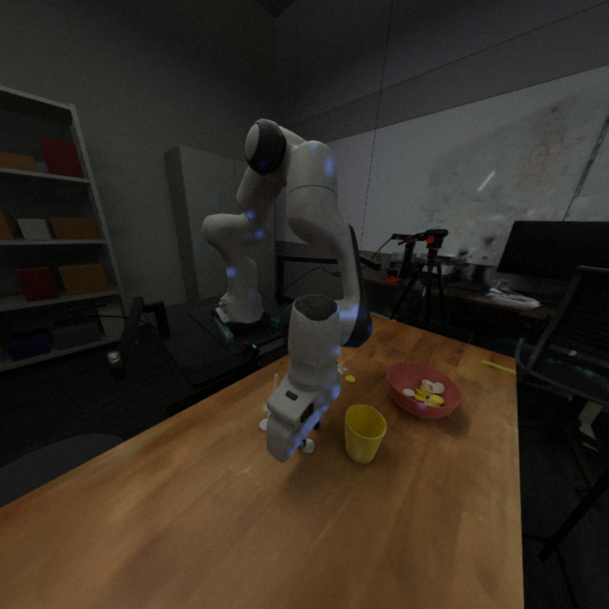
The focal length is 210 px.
**Question:** Is the yellow cup at <361, 425> small enough across to fit a 3cm opening? (yes/no)
**Answer:** no

**Question:** Work out how far the yellow cup at <361, 425> is from the camera's viewpoint. Answer in centimeters. Round it.
**Answer:** 45

**Question:** From the camera, how far is the red bowl at <403, 373> (centimeters)? Round it.
**Answer:** 62

